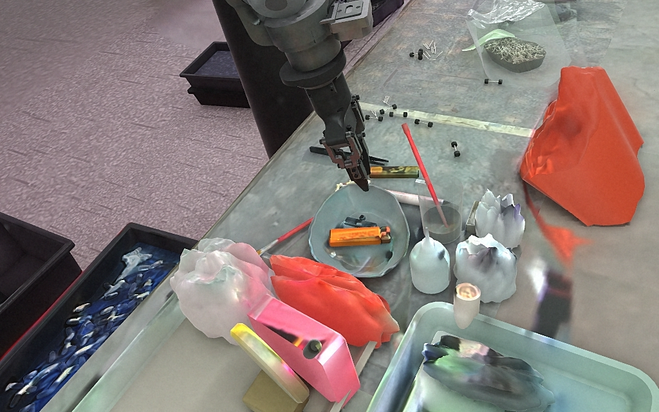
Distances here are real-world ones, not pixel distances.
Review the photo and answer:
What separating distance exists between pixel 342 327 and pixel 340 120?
24.2 cm

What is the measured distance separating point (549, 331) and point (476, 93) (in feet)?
1.506

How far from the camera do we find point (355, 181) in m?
0.694

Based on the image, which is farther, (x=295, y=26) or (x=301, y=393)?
(x=295, y=26)

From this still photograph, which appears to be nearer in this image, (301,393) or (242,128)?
(301,393)

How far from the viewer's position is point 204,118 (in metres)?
2.432

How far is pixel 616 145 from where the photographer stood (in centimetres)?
68.2

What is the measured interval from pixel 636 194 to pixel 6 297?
3.801 feet

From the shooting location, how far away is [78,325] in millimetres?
1024

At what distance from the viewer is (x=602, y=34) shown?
93.8 centimetres

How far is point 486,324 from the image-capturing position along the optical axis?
1.850 ft

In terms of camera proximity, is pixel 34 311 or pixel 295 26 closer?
pixel 295 26

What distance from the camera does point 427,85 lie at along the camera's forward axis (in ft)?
3.060

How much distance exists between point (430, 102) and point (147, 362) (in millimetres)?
604

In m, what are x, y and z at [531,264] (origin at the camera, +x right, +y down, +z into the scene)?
(0.245, 0.072, 0.630)

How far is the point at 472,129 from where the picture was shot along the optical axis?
2.704 feet

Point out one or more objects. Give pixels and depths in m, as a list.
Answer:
- clear bag [508, 39]: 0.847 m
- translucent bag [232, 269]: 0.565 m
- speckled lighter [404, 170]: 0.774 m
- red plastic bag [573, 147]: 0.678 m
- orange lighter [378, 235]: 0.689 m
- pink holder [326, 369]: 0.483 m

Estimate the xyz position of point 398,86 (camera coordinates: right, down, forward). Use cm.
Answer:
(12.6, -21.8, 94.7)
